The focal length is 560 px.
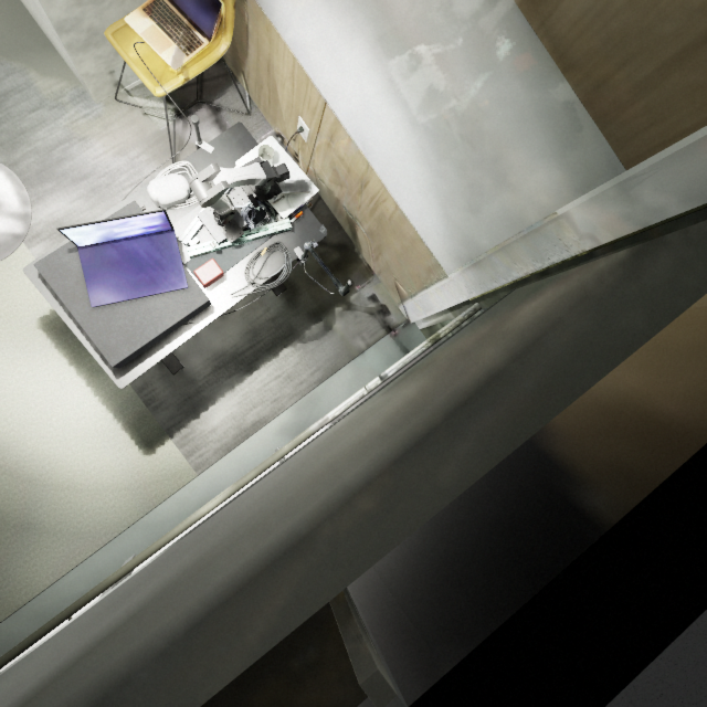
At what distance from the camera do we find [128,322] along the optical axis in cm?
212.4

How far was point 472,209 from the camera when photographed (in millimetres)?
1977

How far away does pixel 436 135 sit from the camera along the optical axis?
1.875 m

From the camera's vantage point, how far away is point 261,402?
3206mm

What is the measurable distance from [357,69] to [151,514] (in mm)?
2431

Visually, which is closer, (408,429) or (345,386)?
(408,429)

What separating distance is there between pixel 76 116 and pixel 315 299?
5.407ft

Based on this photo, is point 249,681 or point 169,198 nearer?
point 249,681

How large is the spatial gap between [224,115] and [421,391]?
8.137ft

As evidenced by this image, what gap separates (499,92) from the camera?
4.897 ft

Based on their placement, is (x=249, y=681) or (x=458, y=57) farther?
(x=458, y=57)

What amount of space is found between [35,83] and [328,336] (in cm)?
211.2

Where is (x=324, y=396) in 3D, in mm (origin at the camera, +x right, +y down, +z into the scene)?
(-170, 247, 3270)

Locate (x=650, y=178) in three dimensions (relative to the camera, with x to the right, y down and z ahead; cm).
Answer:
(66.3, -39.1, 126.0)

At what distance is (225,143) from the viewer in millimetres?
2358

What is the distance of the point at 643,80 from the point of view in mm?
1124

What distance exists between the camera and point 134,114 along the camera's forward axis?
316.2 cm
